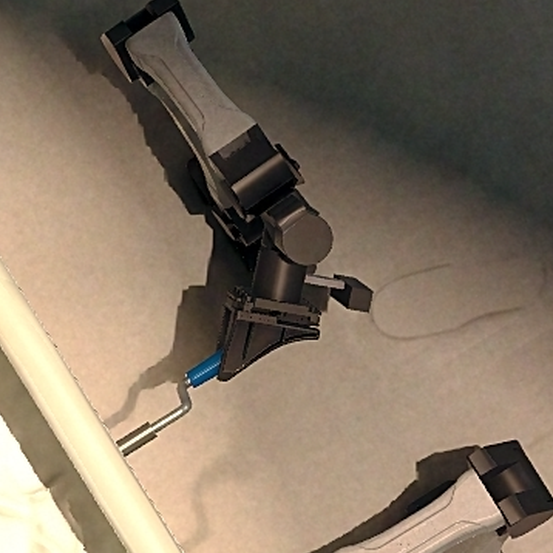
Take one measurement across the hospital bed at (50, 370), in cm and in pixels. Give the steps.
Physical span ≈ 4.7 cm
Opposite edges: (26, 386), (66, 361)
Span in the image = sqrt((66 - 26)^2 + (386 - 361)^2) = 47 px
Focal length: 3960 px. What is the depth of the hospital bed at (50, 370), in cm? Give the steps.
Distance from the camera = focal length * physical span / span in the image = 3960 * 4.7 / 47 = 396.0 cm
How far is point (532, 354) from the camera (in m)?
4.75
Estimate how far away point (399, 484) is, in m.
4.73
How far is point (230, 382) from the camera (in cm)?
476.7
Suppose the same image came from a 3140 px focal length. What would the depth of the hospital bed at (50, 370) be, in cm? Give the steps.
Distance from the camera = focal length * physical span / span in the image = 3140 * 4.7 / 47 = 314.0 cm
